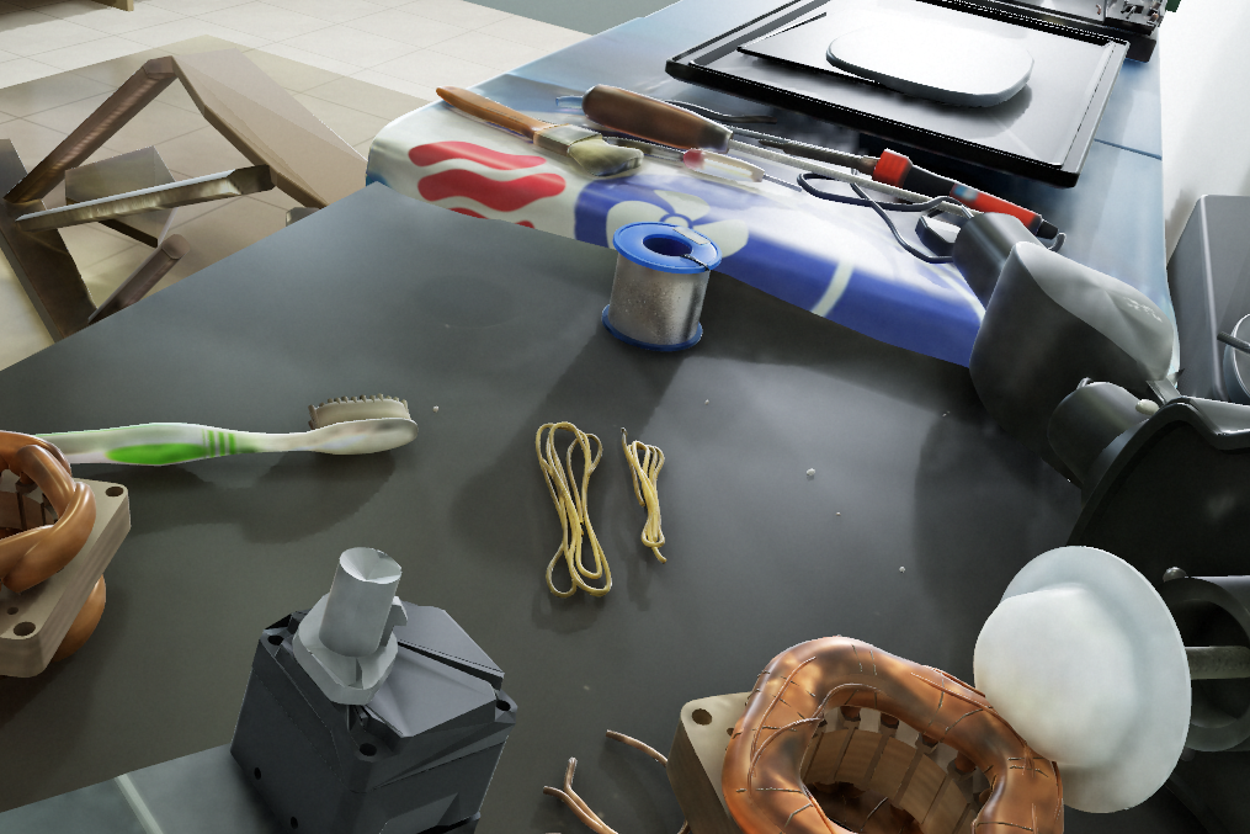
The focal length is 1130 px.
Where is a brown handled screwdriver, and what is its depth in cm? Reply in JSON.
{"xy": [617, 101], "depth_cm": 83.6}
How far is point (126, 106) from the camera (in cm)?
174.7
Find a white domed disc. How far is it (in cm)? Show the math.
Pixel: (1064, 612)
Endpoints: (1016, 574), (1169, 775)
Size in the image = √((1169 - 1016)² + (775 - 574)²) = 253 px
Actual size ≈ 6.1 cm
Distance from the camera = focal length × actual size / size in the image = 1130 × 6.1 / 253 = 27.2 cm
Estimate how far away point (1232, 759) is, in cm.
29.8
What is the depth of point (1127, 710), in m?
0.251
